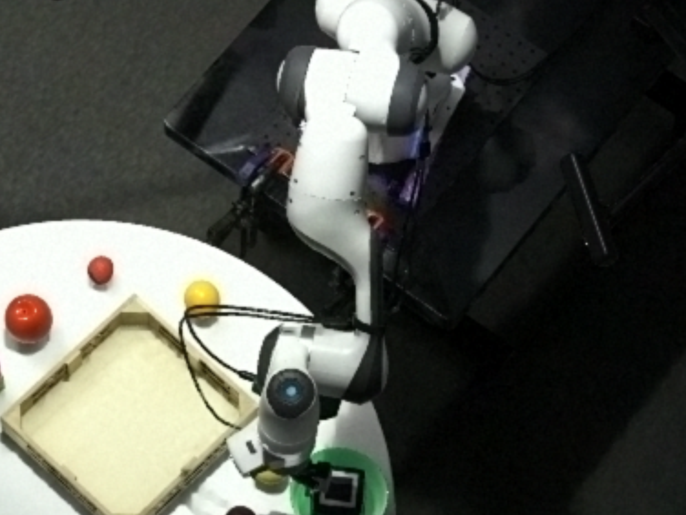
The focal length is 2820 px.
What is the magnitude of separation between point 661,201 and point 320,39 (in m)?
1.050

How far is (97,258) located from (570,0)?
3.074 ft

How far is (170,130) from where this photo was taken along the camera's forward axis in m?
4.694

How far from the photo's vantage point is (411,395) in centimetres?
534.6

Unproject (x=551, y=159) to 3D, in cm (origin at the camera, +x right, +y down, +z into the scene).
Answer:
(34.7, -16.2, 469.5)

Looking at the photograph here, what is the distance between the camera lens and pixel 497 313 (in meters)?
5.428

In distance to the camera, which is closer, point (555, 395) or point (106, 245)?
point (106, 245)

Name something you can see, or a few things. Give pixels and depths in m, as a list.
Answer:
- toy block [340,504]: 4.340 m
- wooden box [99,431]: 4.479 m
- big red tomato [31,313]: 4.486 m

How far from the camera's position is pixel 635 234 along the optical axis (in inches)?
217.07

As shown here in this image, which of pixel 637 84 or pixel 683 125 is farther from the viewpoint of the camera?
pixel 683 125

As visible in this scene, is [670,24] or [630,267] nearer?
[670,24]

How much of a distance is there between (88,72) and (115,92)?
0.072 metres

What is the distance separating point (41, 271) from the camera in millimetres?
4602

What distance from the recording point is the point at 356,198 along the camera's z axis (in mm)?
3977

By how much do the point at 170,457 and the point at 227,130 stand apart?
0.579 metres

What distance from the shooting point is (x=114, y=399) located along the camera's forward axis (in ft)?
14.779

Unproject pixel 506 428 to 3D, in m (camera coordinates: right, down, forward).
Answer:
(0.307, 0.321, 5.325)

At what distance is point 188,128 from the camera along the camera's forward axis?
15.382 feet
